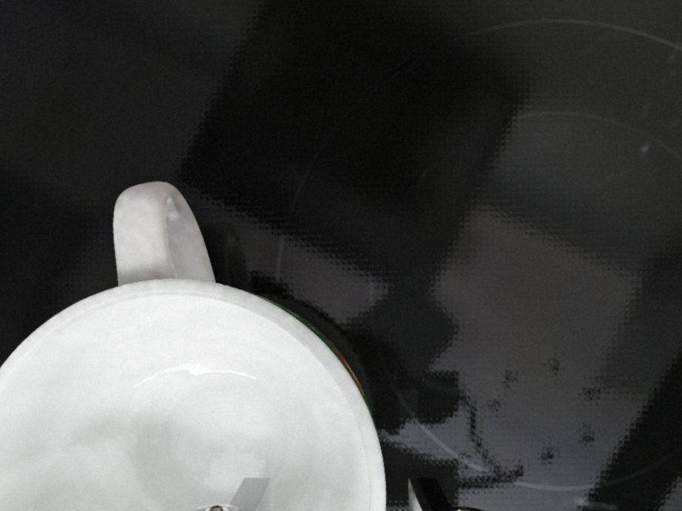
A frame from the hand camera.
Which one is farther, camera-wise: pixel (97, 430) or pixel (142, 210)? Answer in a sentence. In this photo, of pixel (97, 430) and pixel (142, 210), the more distant one is pixel (97, 430).
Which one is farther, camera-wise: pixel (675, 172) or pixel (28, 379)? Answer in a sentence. In this photo, of pixel (675, 172) and pixel (28, 379), the more distant one is pixel (675, 172).
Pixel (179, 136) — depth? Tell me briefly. The depth at pixel (179, 136) is 29.1 centimeters.
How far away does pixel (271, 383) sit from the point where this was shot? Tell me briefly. The range from the camera to pixel (271, 383) is 27.3 centimeters.
